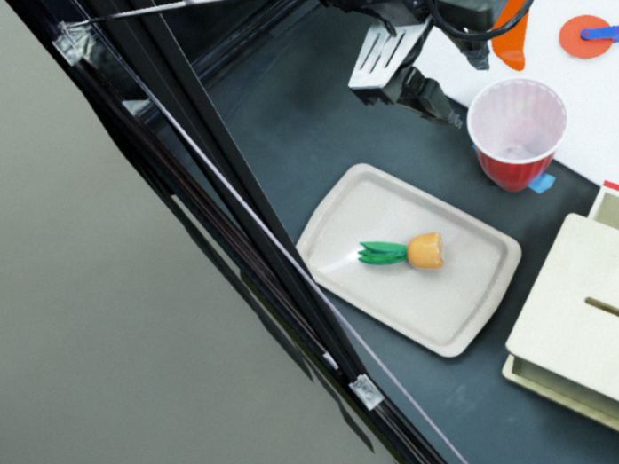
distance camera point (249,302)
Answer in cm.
145.5 centimetres
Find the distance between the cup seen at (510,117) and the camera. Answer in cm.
93.4 centimetres
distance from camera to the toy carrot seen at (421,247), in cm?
90.3 centimetres
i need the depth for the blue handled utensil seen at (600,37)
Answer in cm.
97.7 centimetres
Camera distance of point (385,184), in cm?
97.3 centimetres
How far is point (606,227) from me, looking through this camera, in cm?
80.1 centimetres
